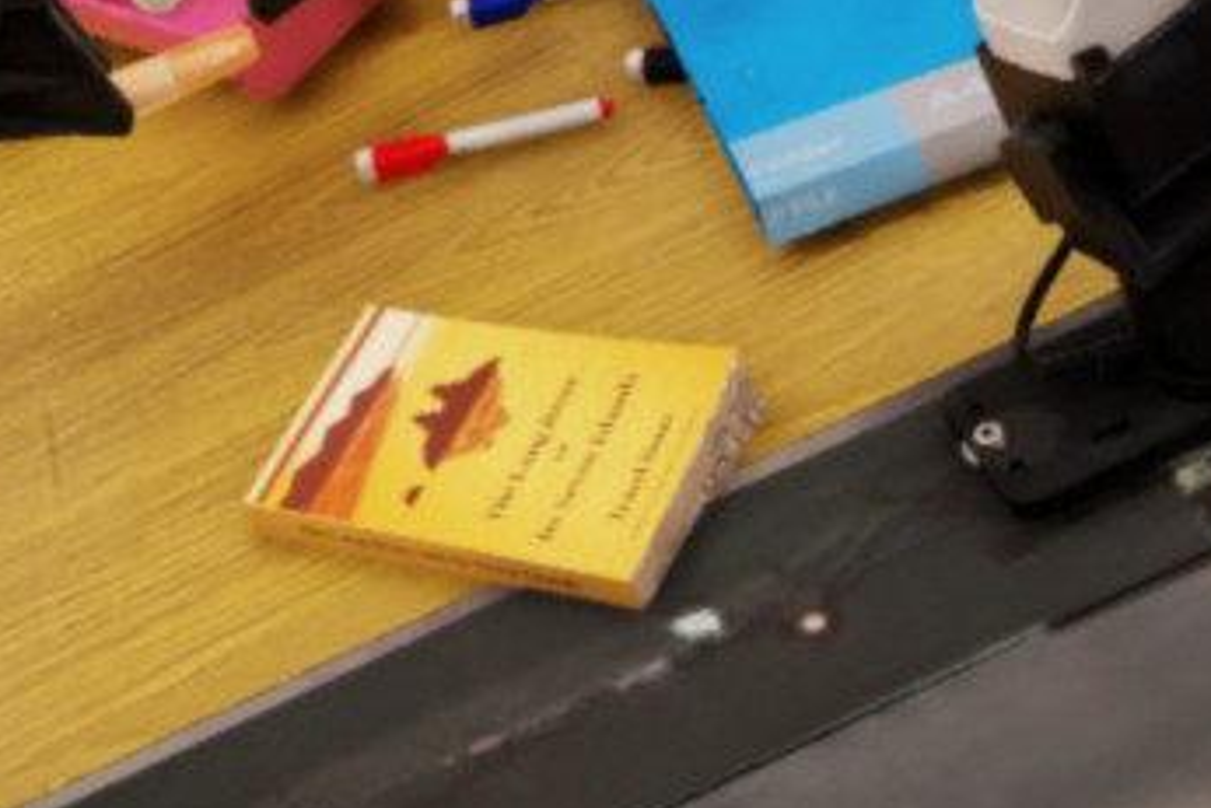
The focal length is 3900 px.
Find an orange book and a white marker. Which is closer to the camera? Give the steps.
Orange book: pixel (481, 456), depth ≈ 148.4 cm
White marker: pixel (460, 138), depth ≈ 165.0 cm
Compare the depths: 148.4 < 165.0
Closer: orange book
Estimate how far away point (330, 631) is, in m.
1.47
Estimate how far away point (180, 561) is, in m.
1.53
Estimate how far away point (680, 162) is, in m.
1.60
